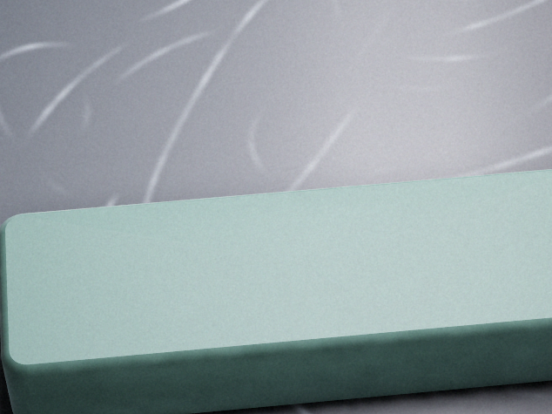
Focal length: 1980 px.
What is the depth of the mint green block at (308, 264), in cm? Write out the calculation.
True size ≈ 4.9 cm
Edge pixels: (302, 190), (321, 401)
Apparent size = √((321 − 302)² + (401 − 190)²) = 212 px
Depth = focal length × true size / apparent size = 1980 × 4.9 / 212 = 45.8 cm
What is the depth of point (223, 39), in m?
0.518
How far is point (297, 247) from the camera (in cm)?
44.7
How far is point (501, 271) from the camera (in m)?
0.444
